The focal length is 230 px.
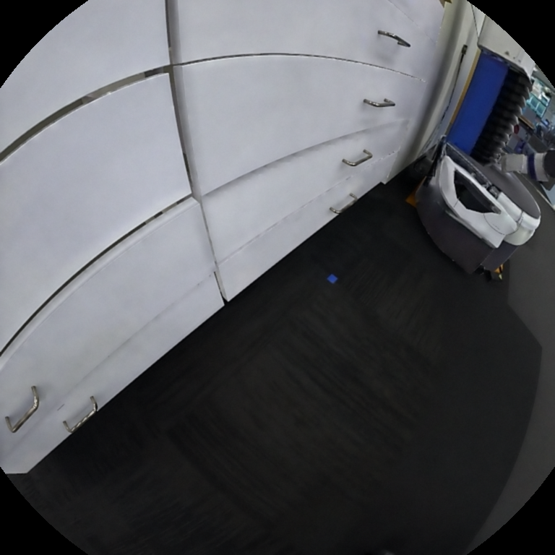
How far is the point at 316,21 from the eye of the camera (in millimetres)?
140

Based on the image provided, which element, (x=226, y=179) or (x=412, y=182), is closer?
(x=226, y=179)

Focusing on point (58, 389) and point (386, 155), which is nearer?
point (58, 389)

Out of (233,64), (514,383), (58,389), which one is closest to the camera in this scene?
(233,64)

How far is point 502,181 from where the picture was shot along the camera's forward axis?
506mm

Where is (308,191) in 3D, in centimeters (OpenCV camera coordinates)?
(6.1, -16.7, 42.6)

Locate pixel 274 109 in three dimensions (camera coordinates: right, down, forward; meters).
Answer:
(-0.004, -0.189, 0.213)

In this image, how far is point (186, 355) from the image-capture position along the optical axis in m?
0.515

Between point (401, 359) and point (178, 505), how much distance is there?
673mm

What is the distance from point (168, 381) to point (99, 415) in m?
0.239

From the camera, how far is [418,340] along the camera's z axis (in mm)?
561

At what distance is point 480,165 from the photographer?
1.729 feet

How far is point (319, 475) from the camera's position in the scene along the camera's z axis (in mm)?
378

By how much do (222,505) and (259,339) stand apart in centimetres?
42.8

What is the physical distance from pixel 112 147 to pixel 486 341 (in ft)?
3.345

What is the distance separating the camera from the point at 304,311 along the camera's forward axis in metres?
0.596

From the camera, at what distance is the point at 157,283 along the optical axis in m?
0.264

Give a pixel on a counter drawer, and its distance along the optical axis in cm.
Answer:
[282,235], 46.2 cm
